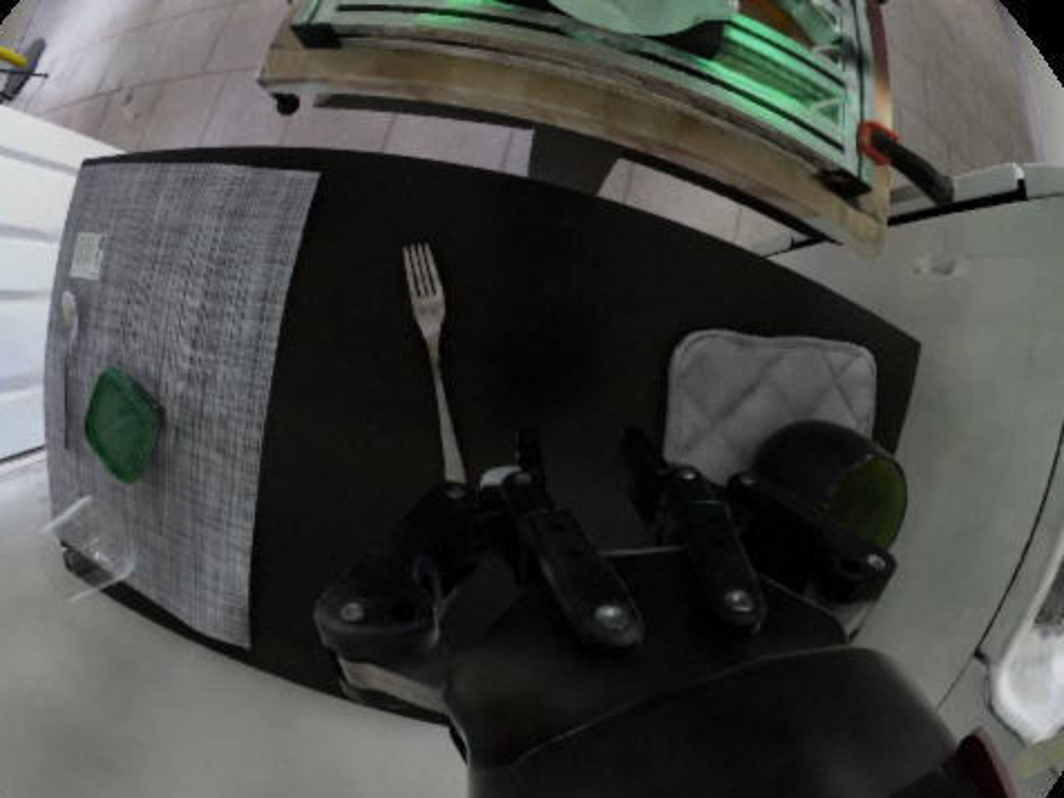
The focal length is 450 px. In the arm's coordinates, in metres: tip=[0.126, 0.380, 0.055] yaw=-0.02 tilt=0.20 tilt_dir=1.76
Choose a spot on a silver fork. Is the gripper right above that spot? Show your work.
Silver fork: at (432, 314)
Where the gripper would land: (546, 398)
Gap right in the picture ≈ -0.080 m
Gap up in the picture ≈ 0.060 m
Picture right, in the arm's axes = (cos(yaw), sin(yaw)) = (cos(-0.02), sin(-0.02)) = (1.000, -0.020)
Picture up, in the arm's axes = (-sin(yaw), cos(yaw)) = (0.020, 1.000)
Move = gap right × picture right + gap up × picture up = -0.080 × (1.000, -0.020) + 0.060 × (0.020, 1.000) = (-0.079, 0.062) m
New position = tip + move = (0.126, 0.380) + (-0.079, 0.062) = (0.047, 0.442) m
Length of the move = √((-0.079)² + 0.062²) = 0.100 m
Lined up (within 0.02 m)? 0.100 ≥ 0.02, so no
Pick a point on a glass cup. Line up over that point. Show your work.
Glass cup: at (86, 562)
Where the gripper would land: (546, 398)
Gap right in the picture ≈ -0.394 m
Gap up in the picture ≈ -0.119 m
Picture right, in the arm's axes = (cos(yaw), sin(yaw)) = (cos(-0.02), sin(-0.02)) = (1.000, -0.020)
Picture up, in the arm's axes = (-sin(yaw), cos(yaw)) = (0.020, 1.000)
Move = gap right × picture right + gap up × picture up = -0.394 × (1.000, -0.020) + (-0.119) × (0.020, 1.000) = (-0.396, -0.111) m
New position = tip + move = (0.126, 0.380) + (-0.396, -0.111) = (-0.270, 0.269) m
Length of the move = √((-0.396)² + (-0.111)²) = 0.411 m
Lined up before moving (within 0.02 m)? 0.411 ≥ 0.02, so no
